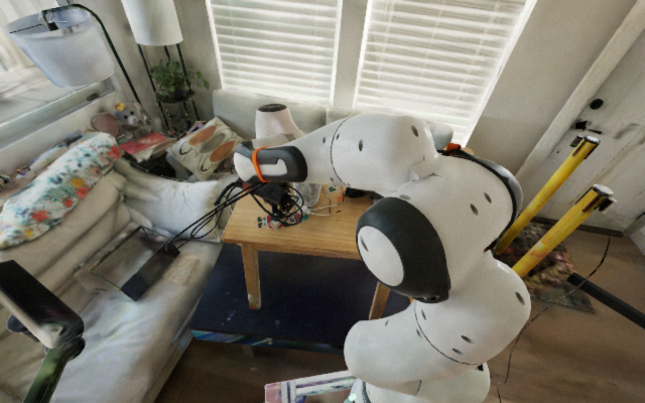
**Question:** How much distance separates the camera from the potted plant at (177, 90)?
(a) 1.90 m
(b) 1.16 m
**Answer:** (a) 1.90 m

**Question:** How far is the flowered cushion at (69, 177) from me, looking through this camera?
(a) 1.30 m
(b) 0.35 m
(c) 0.68 m
**Answer:** (a) 1.30 m

**Question:** Can you tell how far the arc lamp at (46, 43) is from the camera?
(a) 1.23 m
(b) 5.25 m
(c) 2.54 m
(d) 0.60 m
**Answer:** (a) 1.23 m

**Question:** is the red book at (138, 149) more distant from the lens than the barrier post at (550, 238)
(a) No
(b) Yes
**Answer:** (b) Yes

